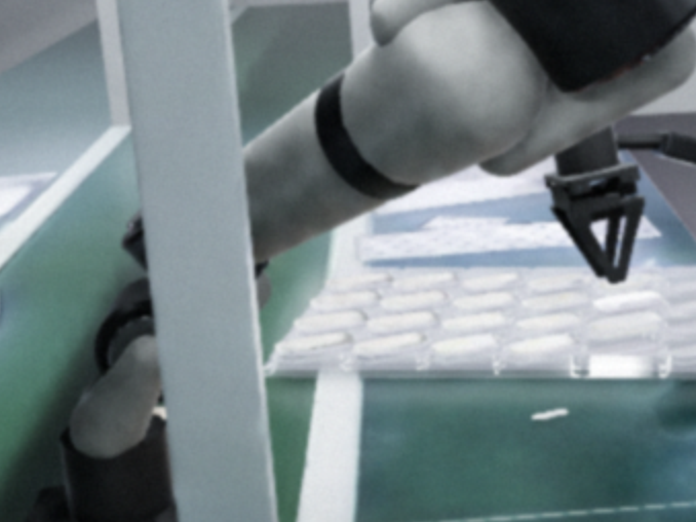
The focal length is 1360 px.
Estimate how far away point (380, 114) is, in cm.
57.8
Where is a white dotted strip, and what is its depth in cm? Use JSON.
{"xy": [423, 245], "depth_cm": 164.5}
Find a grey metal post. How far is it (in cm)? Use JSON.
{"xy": [167, 85], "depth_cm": 47.4}
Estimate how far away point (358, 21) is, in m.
2.445
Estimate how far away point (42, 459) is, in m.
1.111
